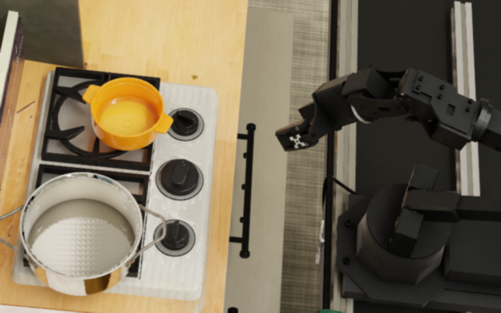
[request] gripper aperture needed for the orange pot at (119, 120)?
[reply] 0.3 ft
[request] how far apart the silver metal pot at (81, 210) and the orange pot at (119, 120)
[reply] 0.5 ft
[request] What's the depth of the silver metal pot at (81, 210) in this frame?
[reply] 5.2 ft
